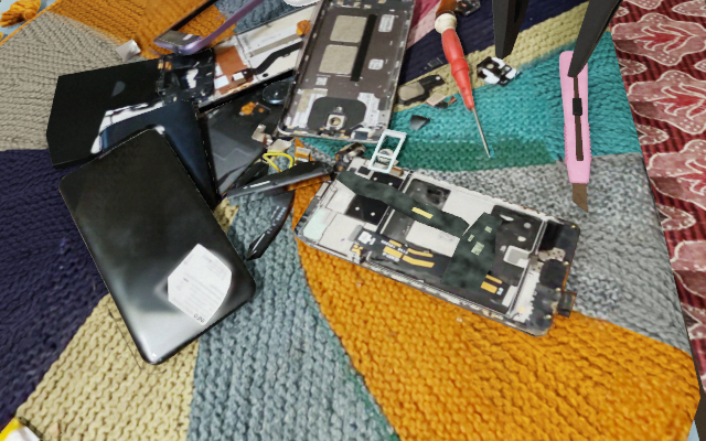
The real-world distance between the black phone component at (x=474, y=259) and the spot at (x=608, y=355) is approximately 7.7 cm.
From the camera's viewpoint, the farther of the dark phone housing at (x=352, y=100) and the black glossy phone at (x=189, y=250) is the dark phone housing.
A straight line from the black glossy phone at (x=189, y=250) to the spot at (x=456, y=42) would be 22.7 cm long.
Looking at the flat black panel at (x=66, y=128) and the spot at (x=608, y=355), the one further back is the flat black panel at (x=66, y=128).
